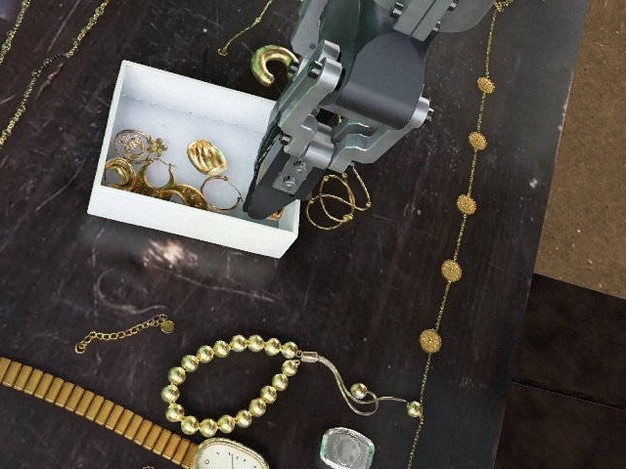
Q: Tell me the distance between the camera and the oval disc seen at (360, 448). Reply in plain English.
A: Estimated at 35.4 centimeters.
Q: From this vantage point, how far off is the gold bead bracelet seen at (417, 409)? Reply in plain English.
A: About 36.5 centimeters from the camera.
Q: How far into the scene is point (505, 11), counting from the camera? Reply in plain English.
A: About 50.5 centimeters.
Q: Any idea how far the gold bead bracelet seen at (417, 409) is from the oval disc seen at (360, 448)? Reply in plain English.
A: About 3.0 centimeters apart.
Q: How far apart, point to point, are the gold disc necklace seen at (469, 207) and the thin gold chain seen at (345, 216)? Reply in plain English.
A: They're about 7.0 centimeters apart.
Q: Work out how far point (454, 187) is from the camera's viewpoint. Reply in plain English.
A: It's 43.4 centimeters away.
